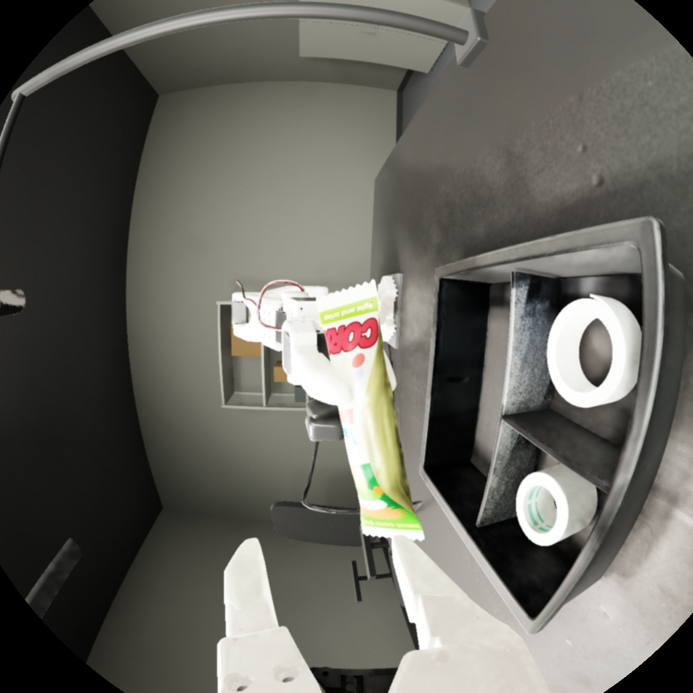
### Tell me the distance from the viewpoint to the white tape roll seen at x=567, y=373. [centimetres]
About 11.3cm.

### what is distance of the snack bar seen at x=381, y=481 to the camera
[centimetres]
About 14.8cm.

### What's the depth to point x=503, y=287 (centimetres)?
About 18.8cm.

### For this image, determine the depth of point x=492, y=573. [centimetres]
About 10.9cm.

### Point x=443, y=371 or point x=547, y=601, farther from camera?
Point x=443, y=371.

